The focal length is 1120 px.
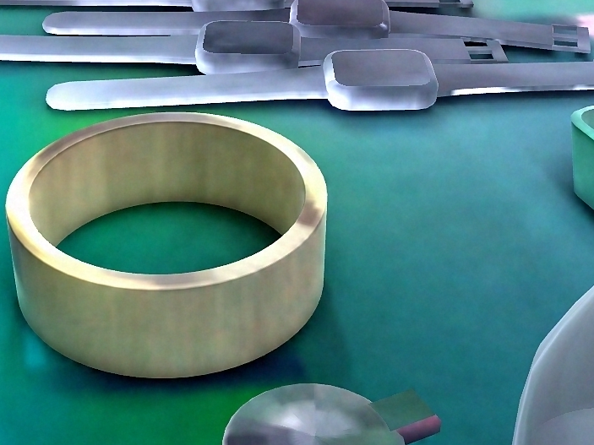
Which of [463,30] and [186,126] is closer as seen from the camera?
[186,126]

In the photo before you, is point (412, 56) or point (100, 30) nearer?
point (412, 56)

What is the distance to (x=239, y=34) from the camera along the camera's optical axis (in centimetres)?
47.9

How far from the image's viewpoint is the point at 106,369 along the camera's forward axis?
318 mm

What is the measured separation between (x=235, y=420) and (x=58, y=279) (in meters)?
0.175

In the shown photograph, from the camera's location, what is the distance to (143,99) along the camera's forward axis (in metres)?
0.446

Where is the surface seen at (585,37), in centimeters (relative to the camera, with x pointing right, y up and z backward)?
(12.6, 8.1, -49.6)

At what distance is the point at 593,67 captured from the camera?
472 millimetres

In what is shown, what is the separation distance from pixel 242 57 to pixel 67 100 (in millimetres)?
74

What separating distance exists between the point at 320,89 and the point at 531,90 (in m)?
0.085

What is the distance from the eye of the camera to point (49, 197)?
0.356m

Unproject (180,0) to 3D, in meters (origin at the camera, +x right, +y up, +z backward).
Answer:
(-0.055, 0.104, -0.520)

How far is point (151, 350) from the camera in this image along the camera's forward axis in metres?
0.312

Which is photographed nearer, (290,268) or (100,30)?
(290,268)

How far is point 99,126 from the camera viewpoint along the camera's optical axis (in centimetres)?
36.9

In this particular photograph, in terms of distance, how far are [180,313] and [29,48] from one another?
221 mm

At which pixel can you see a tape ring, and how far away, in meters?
(113, 164), 0.375 meters

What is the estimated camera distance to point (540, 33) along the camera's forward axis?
0.498m
